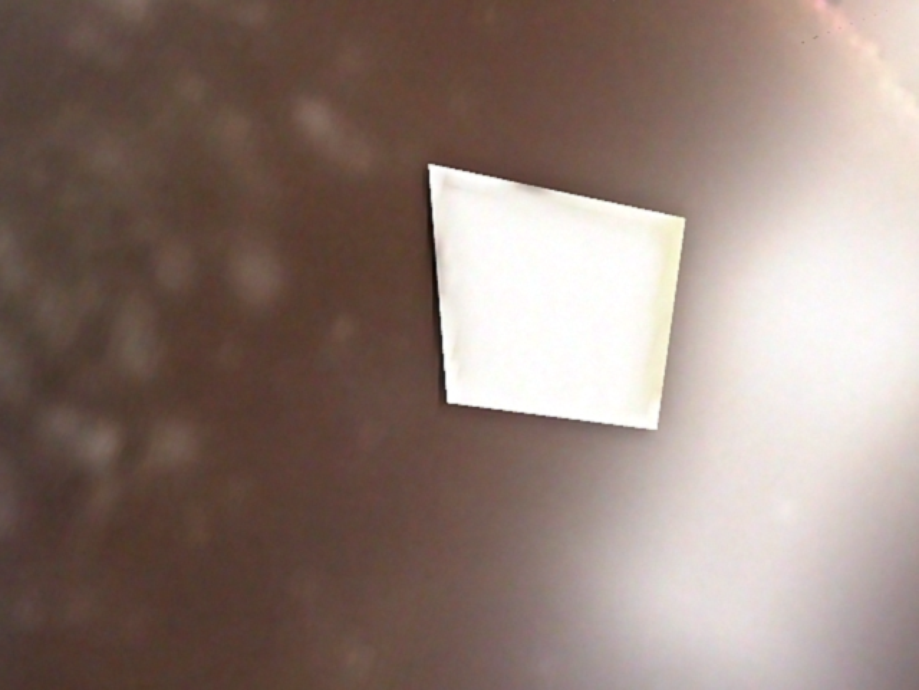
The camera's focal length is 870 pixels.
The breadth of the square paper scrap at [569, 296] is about six centimetres.
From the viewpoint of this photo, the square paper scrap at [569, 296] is twenty-four centimetres away.
